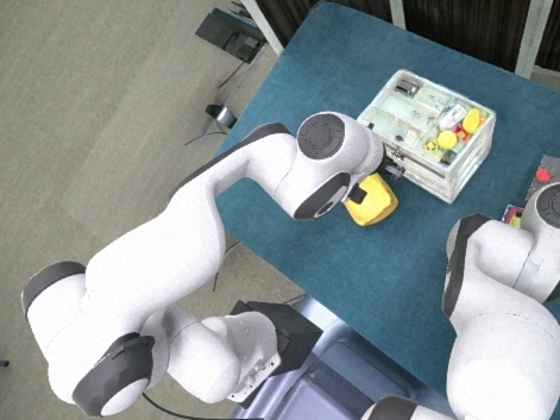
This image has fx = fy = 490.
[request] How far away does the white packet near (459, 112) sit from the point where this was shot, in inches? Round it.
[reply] 39
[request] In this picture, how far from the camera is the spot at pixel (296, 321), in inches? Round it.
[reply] 56
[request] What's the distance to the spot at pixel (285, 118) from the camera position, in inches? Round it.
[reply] 53
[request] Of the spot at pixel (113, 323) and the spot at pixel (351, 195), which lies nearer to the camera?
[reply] spot at pixel (113, 323)
